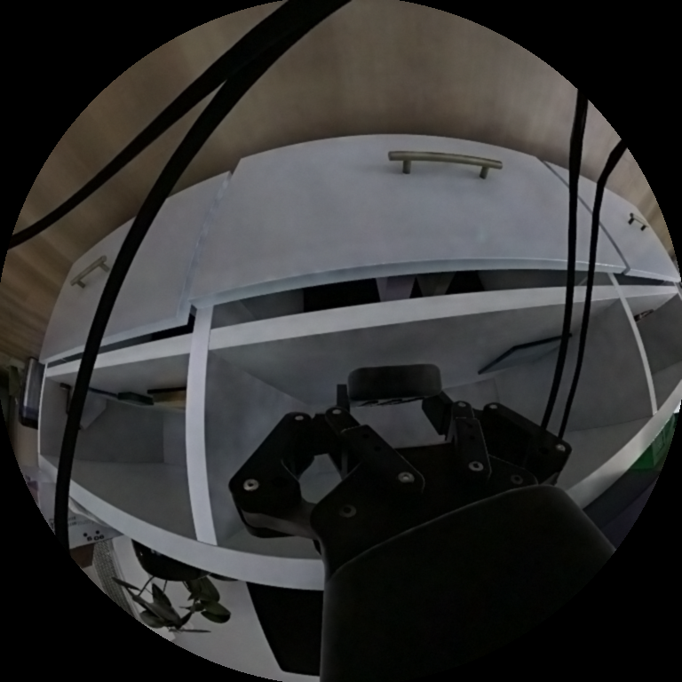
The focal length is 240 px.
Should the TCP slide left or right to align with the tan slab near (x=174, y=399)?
left
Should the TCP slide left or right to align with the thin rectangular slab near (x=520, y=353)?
right
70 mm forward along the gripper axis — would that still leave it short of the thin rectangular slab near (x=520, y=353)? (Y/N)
Y
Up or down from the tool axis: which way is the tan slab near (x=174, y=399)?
down
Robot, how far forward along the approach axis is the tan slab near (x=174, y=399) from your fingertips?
11.1 cm
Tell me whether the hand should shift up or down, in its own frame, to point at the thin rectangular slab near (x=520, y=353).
down
